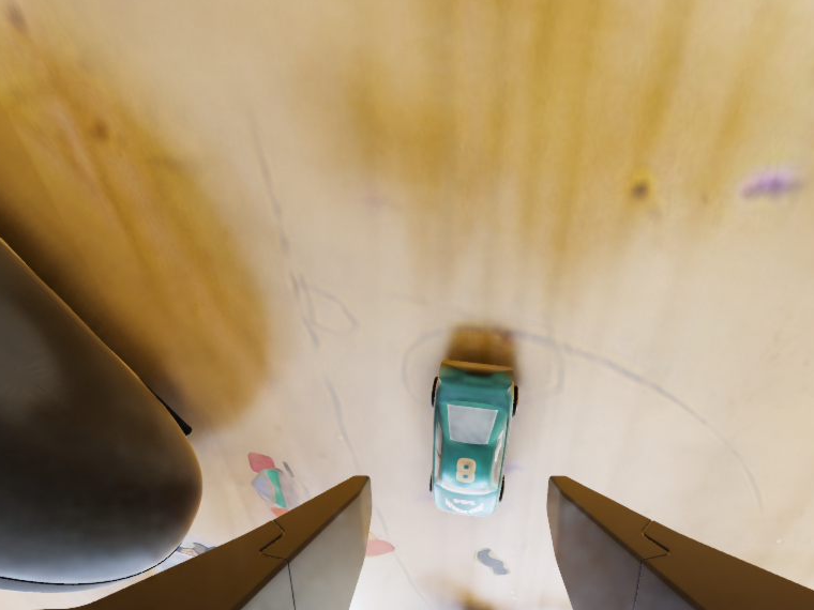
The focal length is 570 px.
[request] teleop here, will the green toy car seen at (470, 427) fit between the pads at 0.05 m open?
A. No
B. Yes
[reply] B
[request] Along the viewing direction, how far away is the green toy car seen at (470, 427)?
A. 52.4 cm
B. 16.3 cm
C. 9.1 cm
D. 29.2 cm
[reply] B
